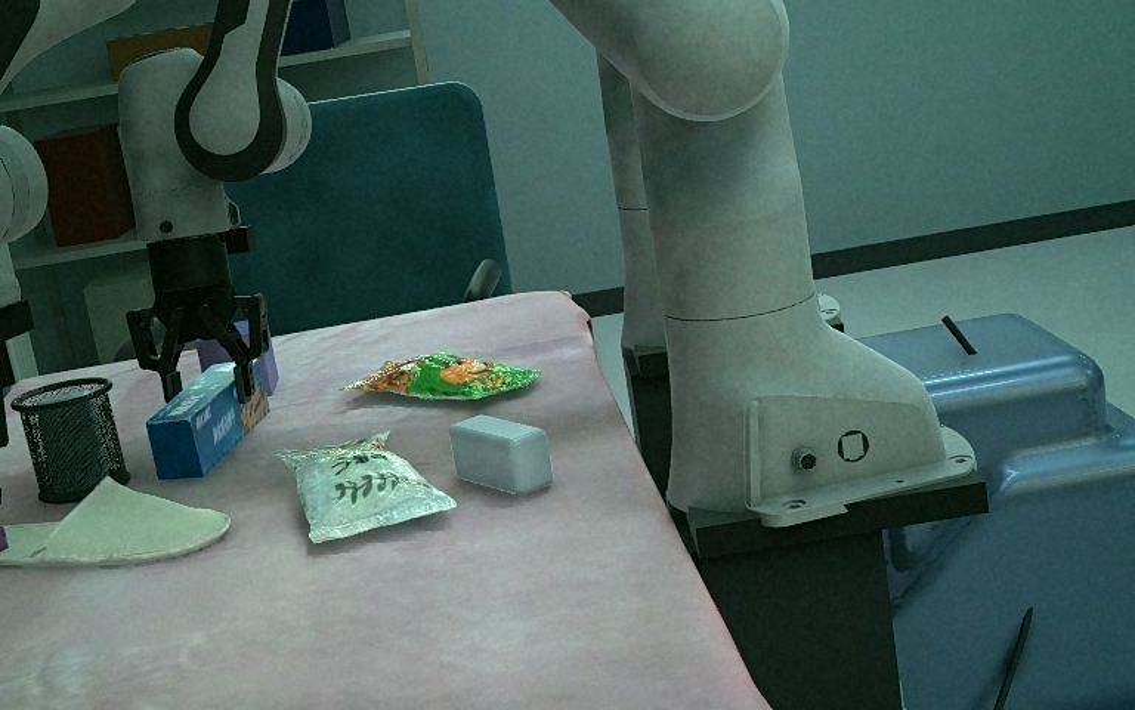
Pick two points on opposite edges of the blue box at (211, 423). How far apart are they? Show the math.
Physical size ≈ 7.6 cm
Edge pixels: (182, 390), (232, 448)
Apparent size = √((232 - 182)² + (448 - 390)²) = 77 px
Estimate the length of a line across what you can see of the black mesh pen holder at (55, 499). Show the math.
Physical size ≈ 8.0 cm
Edge pixels: (29, 453), (116, 427)
Apparent size = √((116 - 29)² + (453 - 427)²) = 91 px
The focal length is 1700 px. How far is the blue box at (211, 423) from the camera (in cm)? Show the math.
Depth = focal length × physical size / apparent size = 1700 × 7.6 / 77 = 167.8 cm
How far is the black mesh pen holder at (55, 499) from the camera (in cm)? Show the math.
Depth = focal length × physical size / apparent size = 1700 × 8.0 / 91 = 149.5 cm
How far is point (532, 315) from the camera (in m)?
2.001
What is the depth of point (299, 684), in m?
1.071
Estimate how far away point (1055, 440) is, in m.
1.399
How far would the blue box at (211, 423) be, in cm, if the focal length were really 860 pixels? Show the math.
Depth = focal length × physical size / apparent size = 860 × 7.6 / 77 = 84.9 cm
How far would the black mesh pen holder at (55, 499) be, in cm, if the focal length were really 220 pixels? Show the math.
Depth = focal length × physical size / apparent size = 220 × 8.0 / 91 = 19.3 cm
